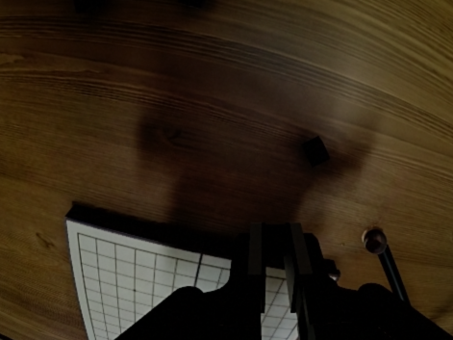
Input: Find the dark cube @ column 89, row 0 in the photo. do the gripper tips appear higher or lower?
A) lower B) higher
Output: A
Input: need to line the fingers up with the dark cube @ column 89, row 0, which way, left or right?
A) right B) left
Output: B
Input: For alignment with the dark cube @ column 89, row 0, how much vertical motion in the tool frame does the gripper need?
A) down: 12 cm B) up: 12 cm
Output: B
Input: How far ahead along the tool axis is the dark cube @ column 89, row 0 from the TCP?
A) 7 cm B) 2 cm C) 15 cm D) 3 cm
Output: D
